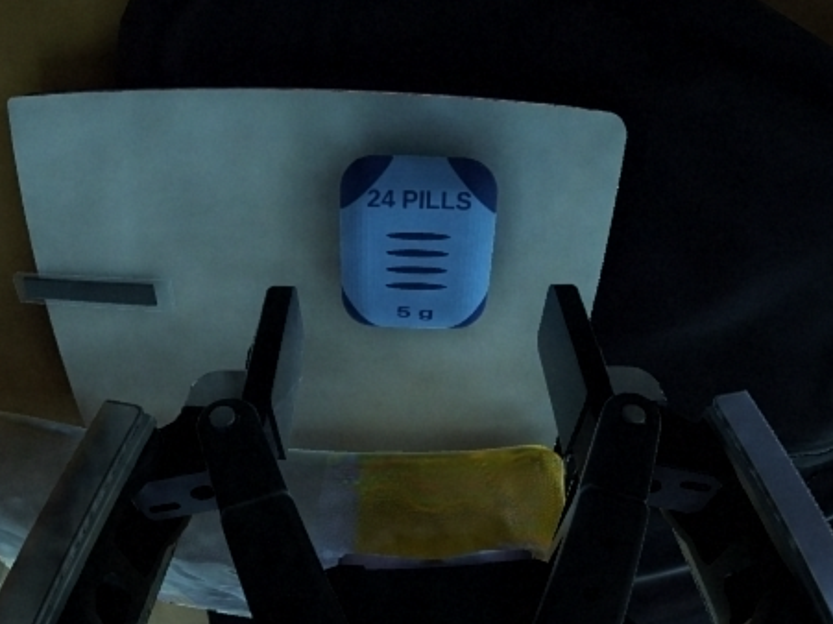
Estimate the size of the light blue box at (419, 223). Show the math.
Real size ≈ 4.9 cm
Edges: (419, 155), (419, 328)
Apparent size = 328 − 155 = 173 px
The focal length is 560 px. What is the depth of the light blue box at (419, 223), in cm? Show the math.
Depth = focal length × real size ÷ apparent size = 560 × 4.9 ÷ 173 = 15.9 cm
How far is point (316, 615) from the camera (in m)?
0.062
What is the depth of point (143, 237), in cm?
17.3
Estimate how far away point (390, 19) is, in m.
0.151
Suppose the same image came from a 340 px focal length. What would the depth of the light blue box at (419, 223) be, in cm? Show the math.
Depth = focal length × real size ÷ apparent size = 340 × 4.9 ÷ 173 = 9.6 cm
